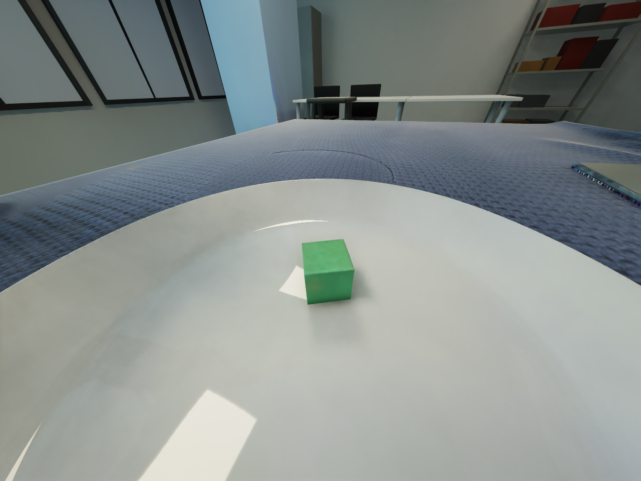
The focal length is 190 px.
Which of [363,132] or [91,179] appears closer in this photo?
[91,179]

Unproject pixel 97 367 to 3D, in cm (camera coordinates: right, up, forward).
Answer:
(-8.2, -4.6, 6.9)

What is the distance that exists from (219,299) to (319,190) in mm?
107

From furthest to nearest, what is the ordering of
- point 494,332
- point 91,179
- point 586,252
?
point 91,179
point 586,252
point 494,332

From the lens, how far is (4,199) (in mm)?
191

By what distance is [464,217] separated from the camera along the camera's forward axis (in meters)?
0.117

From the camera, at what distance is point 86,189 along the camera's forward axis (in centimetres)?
20.8

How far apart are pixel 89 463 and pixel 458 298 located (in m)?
0.136

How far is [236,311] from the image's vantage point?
3.27 inches

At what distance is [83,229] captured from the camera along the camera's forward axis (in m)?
0.145

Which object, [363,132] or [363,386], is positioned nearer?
[363,386]

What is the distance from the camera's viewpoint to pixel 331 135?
0.426m

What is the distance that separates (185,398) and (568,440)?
0.113 m

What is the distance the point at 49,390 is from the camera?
63 millimetres

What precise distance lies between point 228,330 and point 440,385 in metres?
0.079

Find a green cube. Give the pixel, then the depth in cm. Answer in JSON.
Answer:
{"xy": [329, 286], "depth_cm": 7.8}

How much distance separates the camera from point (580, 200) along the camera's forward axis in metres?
0.162

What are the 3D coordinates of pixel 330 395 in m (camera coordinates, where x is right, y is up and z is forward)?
(0.003, -0.049, 0.059)
